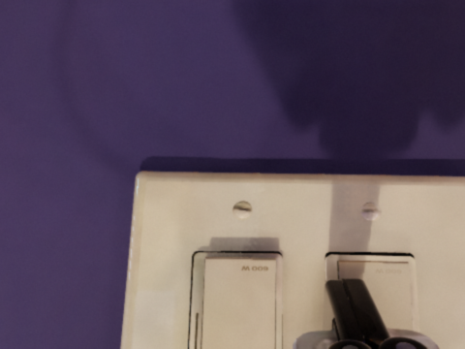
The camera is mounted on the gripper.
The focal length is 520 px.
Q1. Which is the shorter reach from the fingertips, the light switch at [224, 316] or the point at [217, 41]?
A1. the light switch at [224, 316]

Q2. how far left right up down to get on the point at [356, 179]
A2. 1.0 centimeters to the right; 3.3 centimeters up

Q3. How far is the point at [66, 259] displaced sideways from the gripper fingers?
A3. 9.4 centimeters to the left

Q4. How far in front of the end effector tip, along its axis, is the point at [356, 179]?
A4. 3.6 centimeters

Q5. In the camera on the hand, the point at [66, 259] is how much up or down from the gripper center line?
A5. 0.6 centimeters up

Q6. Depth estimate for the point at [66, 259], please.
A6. 18.6 centimeters

